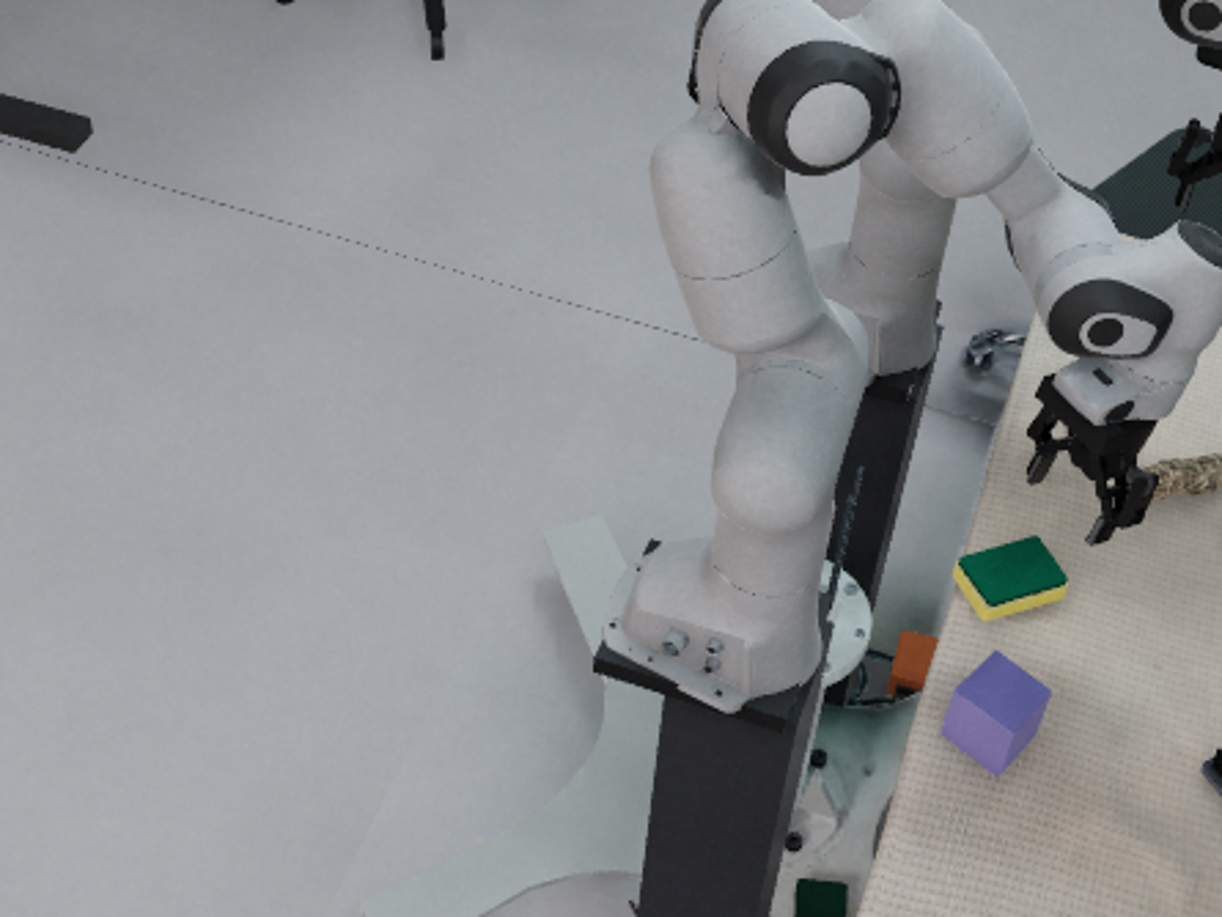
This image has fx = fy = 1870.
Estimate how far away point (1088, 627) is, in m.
1.99
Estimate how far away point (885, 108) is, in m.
1.41
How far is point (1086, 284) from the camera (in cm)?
164.0
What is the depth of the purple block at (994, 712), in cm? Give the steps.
Real span ~ 10.2 cm
Endpoints: (965, 752), (1026, 670)
Span in pixels = sqrt((1026 - 965)**2 + (752 - 670)**2) = 102 px
Depth = focal length * real span / span in pixels = 1870 * 10.2 / 102 = 187.0 cm
